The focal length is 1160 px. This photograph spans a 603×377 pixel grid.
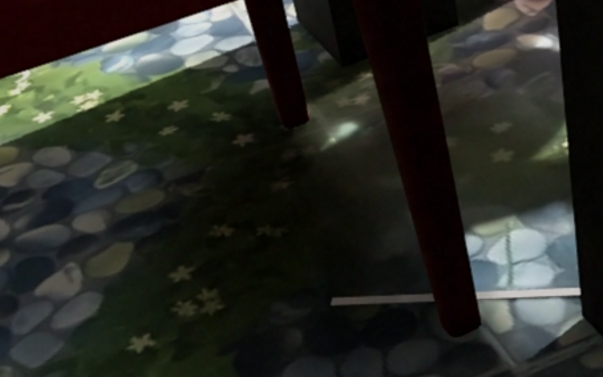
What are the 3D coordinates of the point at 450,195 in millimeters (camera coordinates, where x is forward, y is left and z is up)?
(798, -103, -5)

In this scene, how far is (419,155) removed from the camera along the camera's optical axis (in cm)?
77.5

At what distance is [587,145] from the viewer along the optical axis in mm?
735

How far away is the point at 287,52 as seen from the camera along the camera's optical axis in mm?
1112

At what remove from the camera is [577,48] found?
701 mm

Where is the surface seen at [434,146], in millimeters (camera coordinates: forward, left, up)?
(776, -90, 28)

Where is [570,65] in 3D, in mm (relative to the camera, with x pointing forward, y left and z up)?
(718, -168, 77)

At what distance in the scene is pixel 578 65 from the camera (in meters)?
0.708

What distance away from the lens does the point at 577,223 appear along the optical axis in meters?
0.796

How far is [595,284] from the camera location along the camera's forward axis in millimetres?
804

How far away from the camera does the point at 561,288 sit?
34.61 inches

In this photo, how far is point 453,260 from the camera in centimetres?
82.4
